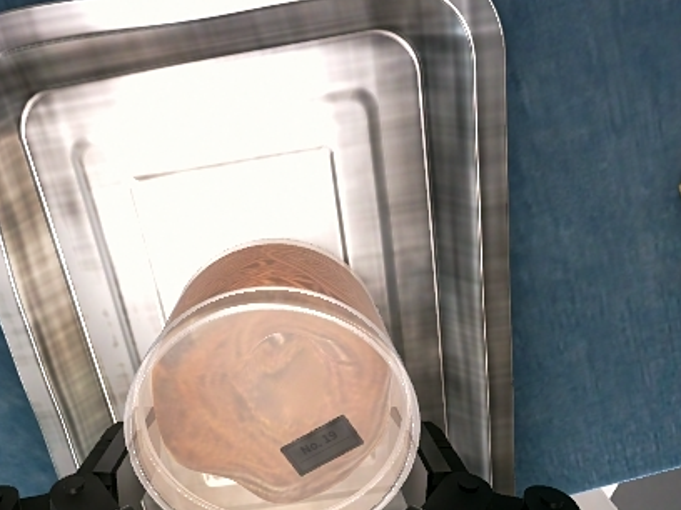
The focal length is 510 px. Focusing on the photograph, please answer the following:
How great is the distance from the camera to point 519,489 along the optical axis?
247 millimetres

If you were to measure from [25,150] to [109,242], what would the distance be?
0.043 m

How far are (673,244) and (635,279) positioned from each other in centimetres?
1.9

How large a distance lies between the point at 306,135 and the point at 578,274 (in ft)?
0.397

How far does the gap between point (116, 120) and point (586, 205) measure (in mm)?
176

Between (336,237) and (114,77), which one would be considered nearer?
(114,77)

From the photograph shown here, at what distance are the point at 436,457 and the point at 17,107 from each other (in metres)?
0.176

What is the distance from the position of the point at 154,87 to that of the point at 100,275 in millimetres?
75

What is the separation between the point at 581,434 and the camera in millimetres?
240

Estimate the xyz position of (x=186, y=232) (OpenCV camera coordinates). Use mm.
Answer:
(-59, -9, 188)

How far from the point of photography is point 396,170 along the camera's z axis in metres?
0.190

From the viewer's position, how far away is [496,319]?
0.645ft

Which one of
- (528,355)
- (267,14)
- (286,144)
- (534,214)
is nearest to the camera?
(267,14)

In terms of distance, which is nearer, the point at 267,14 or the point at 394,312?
the point at 267,14

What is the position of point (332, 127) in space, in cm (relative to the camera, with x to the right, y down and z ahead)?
(-0.3, -4.5, 18.2)

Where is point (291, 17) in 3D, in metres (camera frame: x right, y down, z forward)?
(-0.016, -0.075, 0.161)

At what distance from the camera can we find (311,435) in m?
0.144

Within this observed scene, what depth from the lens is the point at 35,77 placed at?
160 millimetres

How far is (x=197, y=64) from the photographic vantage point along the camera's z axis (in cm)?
17.0

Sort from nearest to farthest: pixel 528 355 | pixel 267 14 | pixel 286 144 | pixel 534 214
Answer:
pixel 267 14
pixel 286 144
pixel 534 214
pixel 528 355

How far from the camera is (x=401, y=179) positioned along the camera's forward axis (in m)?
0.191

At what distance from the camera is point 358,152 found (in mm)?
186
